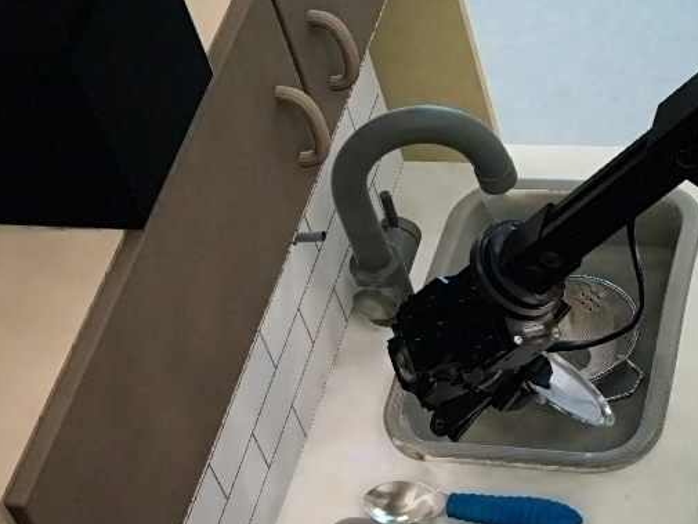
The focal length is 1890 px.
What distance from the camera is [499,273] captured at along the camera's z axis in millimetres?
861

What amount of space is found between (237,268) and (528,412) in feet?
1.59

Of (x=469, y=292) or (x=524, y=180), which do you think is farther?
(x=524, y=180)

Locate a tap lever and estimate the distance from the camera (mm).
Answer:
(393, 219), 1284 mm

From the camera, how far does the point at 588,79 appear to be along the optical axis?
2408mm

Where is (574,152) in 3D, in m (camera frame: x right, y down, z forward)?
(0.161, -0.078, 1.354)

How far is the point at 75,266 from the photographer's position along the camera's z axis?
76.4 cm

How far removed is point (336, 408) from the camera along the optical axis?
1.25 metres

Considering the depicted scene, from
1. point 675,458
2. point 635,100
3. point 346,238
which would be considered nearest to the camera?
point 675,458

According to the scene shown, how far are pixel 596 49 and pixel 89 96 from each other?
1.79 metres

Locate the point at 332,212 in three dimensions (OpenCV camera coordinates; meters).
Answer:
(-0.011, -0.033, 1.265)

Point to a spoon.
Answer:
(492,508)

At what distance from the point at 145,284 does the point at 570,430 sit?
565 mm

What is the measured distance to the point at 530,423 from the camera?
4.219ft

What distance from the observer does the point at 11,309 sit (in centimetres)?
75.6

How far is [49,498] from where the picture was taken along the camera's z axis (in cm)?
70.3

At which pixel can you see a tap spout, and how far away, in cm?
[408,129], 115.9 cm

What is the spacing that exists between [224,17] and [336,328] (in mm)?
460

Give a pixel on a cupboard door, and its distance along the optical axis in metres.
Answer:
[145, 324], 0.770 metres

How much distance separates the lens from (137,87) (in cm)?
75.5
